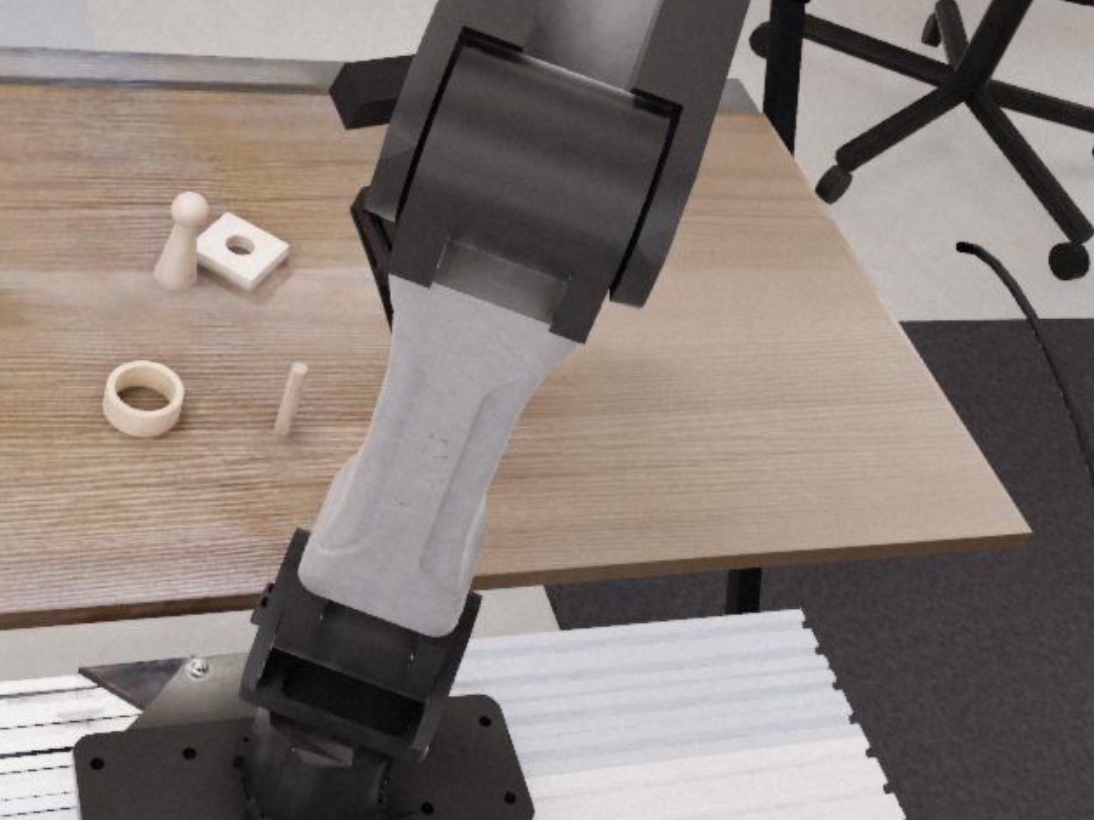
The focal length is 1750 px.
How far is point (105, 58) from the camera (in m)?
1.160
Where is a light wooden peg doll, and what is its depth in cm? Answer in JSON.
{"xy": [182, 244], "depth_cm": 98.9}
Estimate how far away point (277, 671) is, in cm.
72.3
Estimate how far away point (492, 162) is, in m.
0.510
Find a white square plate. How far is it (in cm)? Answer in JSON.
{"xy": [270, 251], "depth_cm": 103.7}
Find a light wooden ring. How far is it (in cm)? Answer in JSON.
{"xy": [148, 423], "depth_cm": 90.6}
